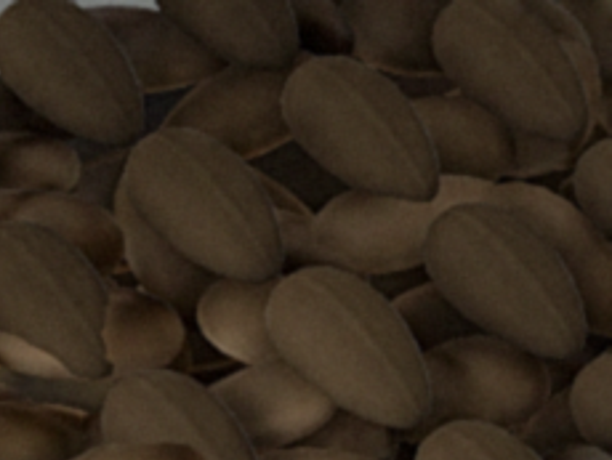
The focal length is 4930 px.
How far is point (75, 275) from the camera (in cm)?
55.5
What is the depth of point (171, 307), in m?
0.56
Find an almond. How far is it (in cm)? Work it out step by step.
Position in the image: (477, 277)
Edge pixels: (440, 212), (579, 352)
Apparent span = √((579 - 440)² + (352 - 212)²) = 197 px
Physical span ≈ 2.3 cm
Distance from the camera = focal length × physical span / apparent span = 4930 × 2.3 / 197 = 57.6 cm
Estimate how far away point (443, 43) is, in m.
0.59
